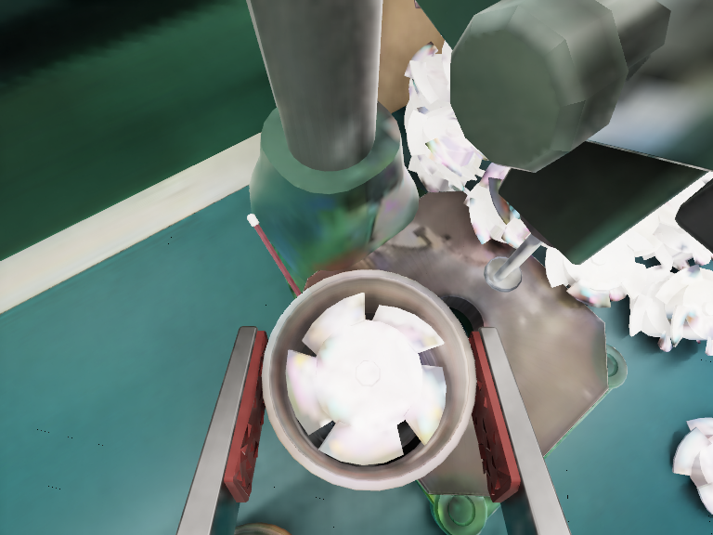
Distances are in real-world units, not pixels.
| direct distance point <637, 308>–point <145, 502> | 27.6 centimetres |
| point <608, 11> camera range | 1.9 centimetres |
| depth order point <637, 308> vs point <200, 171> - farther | point <200, 171> |
